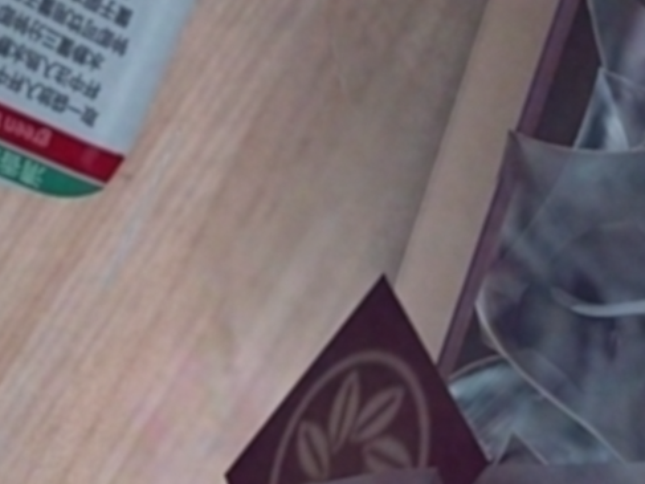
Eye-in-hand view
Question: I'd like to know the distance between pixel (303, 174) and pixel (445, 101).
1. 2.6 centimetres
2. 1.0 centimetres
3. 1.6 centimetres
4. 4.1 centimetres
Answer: 1. 2.6 centimetres

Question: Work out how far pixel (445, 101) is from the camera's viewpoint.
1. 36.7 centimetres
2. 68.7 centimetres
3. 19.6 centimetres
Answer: 3. 19.6 centimetres

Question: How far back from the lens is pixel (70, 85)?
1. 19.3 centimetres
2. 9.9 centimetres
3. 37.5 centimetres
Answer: 1. 19.3 centimetres

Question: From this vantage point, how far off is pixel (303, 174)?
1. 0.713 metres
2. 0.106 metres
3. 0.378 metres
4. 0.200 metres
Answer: 4. 0.200 metres

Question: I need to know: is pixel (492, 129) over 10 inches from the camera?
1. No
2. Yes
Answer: 1. No

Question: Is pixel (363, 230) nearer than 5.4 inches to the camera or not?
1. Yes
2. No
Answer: 2. No

